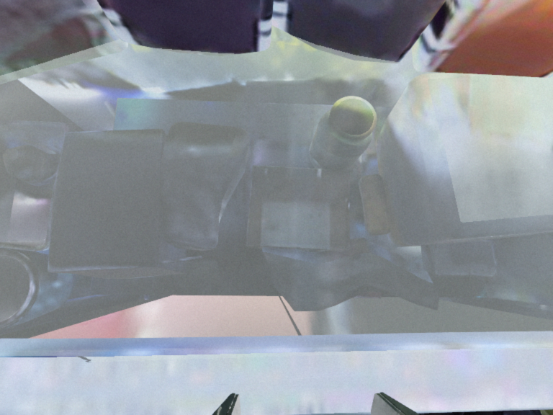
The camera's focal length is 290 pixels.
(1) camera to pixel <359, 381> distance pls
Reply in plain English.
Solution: The depth is 200 mm.
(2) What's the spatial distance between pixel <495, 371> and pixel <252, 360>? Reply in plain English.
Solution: Roughly 175 mm in a straight line.
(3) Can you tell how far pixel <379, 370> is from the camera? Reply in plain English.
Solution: Looks like 202 mm.
